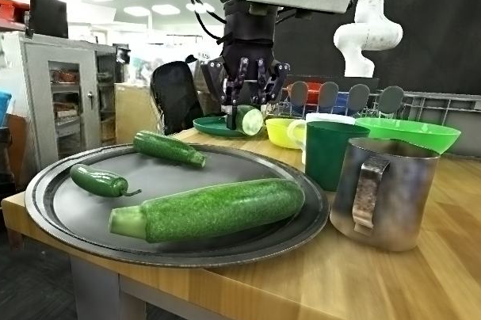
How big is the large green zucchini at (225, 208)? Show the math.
Physical size ≈ 17.6 cm
Edges: (109, 232), (304, 193)
Size in pixels = √((304 − 109)² + (232 − 193)²) = 199 px
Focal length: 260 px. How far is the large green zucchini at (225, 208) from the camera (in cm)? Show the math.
Depth = focal length × physical size ÷ size in pixels = 260 × 17.6 ÷ 199 = 23.0 cm
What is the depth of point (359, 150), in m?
0.224
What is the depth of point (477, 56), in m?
1.231
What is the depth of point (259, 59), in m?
0.367
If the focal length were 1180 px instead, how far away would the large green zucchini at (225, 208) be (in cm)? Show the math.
Depth = focal length × physical size ÷ size in pixels = 1180 × 17.6 ÷ 199 = 104.4 cm
